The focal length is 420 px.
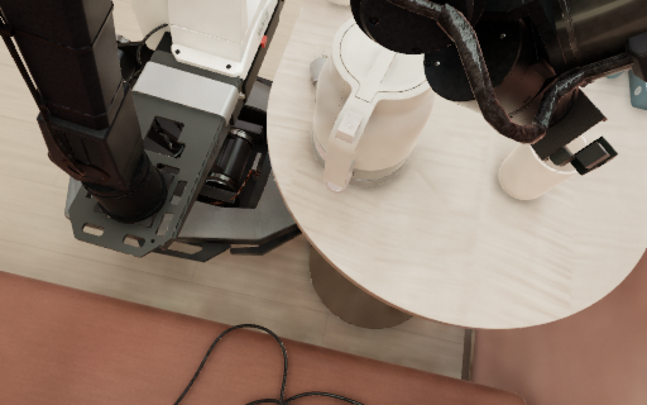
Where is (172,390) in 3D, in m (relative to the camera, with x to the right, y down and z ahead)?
(-0.271, 0.337, 0.749)

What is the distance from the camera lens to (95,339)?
772 mm

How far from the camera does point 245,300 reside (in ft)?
4.112

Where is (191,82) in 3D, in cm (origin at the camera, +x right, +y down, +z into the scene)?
(-20.5, -18.5, 64.7)

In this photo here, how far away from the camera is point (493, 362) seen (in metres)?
1.052

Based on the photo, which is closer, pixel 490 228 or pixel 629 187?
pixel 490 228

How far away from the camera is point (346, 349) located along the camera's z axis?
4.006 feet

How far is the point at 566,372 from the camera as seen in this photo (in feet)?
2.505

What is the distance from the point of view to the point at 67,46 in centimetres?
26.4

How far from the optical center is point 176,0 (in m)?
0.598

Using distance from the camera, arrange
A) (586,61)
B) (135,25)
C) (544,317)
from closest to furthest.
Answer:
(586,61) < (544,317) < (135,25)

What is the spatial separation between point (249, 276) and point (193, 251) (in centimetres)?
19.2

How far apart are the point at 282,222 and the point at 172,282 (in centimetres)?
43.4

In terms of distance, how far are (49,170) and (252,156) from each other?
0.688 metres

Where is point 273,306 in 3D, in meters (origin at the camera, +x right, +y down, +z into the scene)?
(-0.150, 0.313, 1.252)

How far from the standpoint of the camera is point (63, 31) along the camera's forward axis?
252 mm

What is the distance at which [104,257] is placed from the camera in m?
1.272

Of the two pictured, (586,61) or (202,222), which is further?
(202,222)

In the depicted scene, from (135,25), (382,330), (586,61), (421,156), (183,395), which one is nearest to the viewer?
(586,61)

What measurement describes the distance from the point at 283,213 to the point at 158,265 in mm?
469

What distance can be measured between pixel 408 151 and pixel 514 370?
27.03 inches

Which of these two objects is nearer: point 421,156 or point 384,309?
point 421,156

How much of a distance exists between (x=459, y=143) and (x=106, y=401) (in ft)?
2.421
